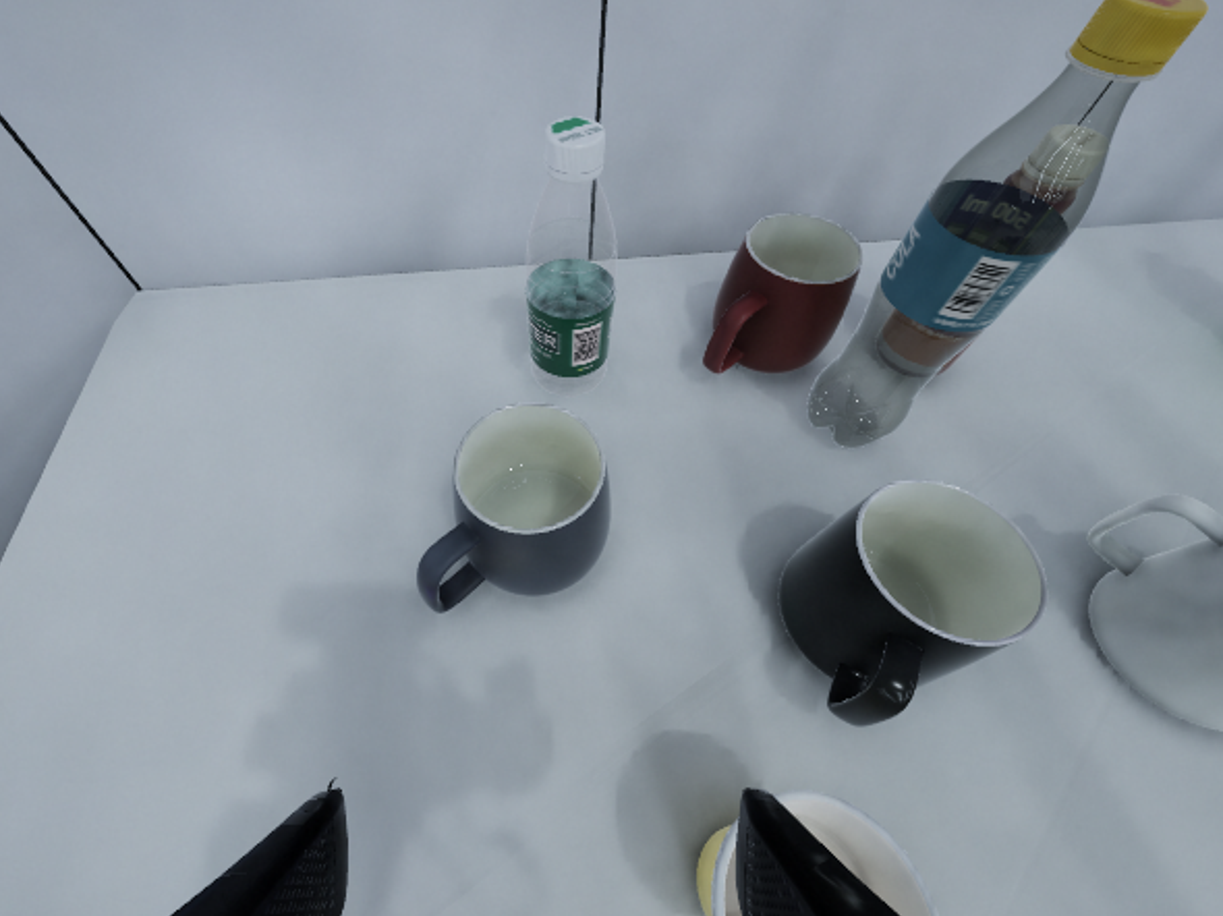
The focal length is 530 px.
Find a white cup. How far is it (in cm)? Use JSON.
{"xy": [1215, 626], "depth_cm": 25.3}
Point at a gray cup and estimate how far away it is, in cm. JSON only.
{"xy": [539, 475], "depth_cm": 34.5}
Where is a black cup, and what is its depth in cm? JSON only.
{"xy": [937, 546], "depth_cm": 29.4}
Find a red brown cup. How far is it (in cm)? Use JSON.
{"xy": [809, 295], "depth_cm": 34.8}
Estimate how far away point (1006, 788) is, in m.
0.270
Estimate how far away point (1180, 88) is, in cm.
41.8
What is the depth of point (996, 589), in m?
0.263
